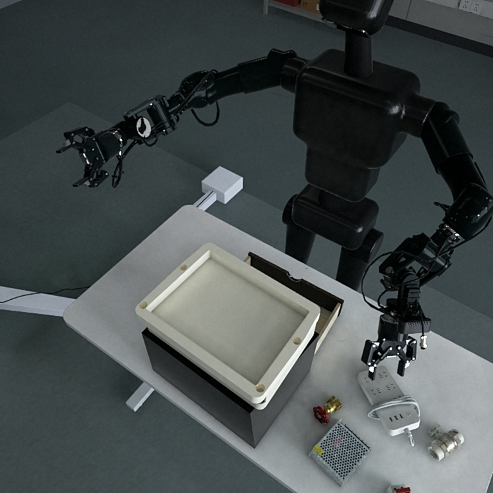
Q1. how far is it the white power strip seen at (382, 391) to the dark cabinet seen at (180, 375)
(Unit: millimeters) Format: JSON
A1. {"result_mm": 527}

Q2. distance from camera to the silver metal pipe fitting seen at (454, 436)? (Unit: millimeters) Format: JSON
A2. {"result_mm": 1155}

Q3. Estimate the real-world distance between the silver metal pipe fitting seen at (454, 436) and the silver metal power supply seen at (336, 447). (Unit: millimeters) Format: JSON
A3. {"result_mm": 292}

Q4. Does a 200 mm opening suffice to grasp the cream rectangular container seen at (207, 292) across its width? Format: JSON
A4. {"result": false}

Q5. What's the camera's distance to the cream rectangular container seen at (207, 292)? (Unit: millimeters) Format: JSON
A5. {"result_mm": 1145}

